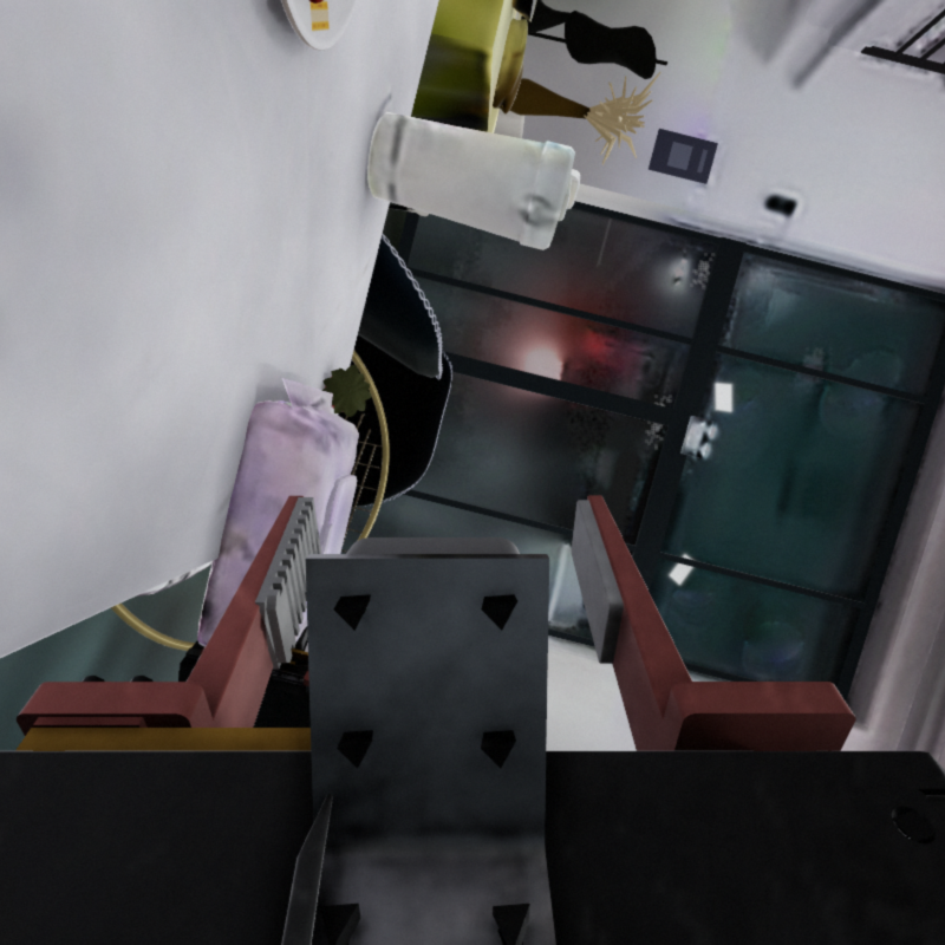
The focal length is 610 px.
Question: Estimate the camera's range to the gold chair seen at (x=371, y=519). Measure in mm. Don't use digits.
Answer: one thousand one hundred fifty-six millimetres

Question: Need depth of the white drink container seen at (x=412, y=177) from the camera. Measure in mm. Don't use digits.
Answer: four hundred ninety-one millimetres

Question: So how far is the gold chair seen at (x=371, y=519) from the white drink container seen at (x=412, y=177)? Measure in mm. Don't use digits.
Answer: seven hundred fifty-one millimetres

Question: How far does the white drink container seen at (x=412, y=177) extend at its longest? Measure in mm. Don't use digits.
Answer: one hundred thirty-four millimetres

